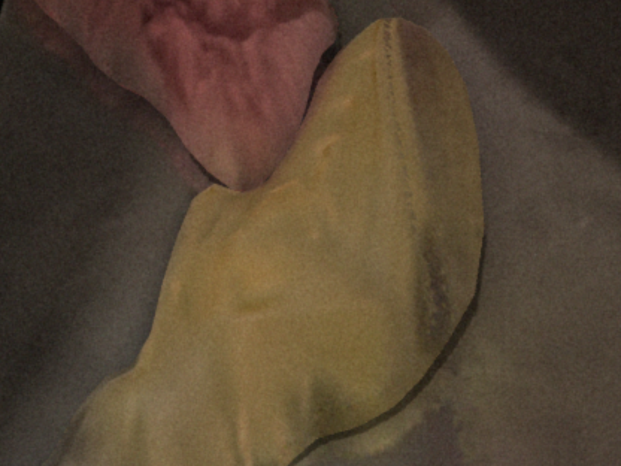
Prompt: In three-dimensional space, how far apart are the point at (366, 224) and the point at (212, 365)?
Response: 6.3 centimetres

Prompt: Quick one: depth of the point at (85, 27)?
Response: 33.5 centimetres

Prompt: how far the point at (227, 341) from the point at (359, 345)
Response: 3.8 centimetres

Prompt: Give me the depth of the point at (102, 384).
Response: 27.8 centimetres

Prompt: What distance separates the point at (212, 365) from the camera?
Response: 27.2 centimetres

Prompt: How far into the scene is the point at (251, 454), counting from the camera?
Response: 26.8 centimetres

Prompt: I'd like the distance from the camera to the point at (366, 224).
Response: 28.7 centimetres

Prompt: Roughly how far is the point at (102, 384) from the point at (251, 454) in the actual scene?
Response: 4.9 centimetres

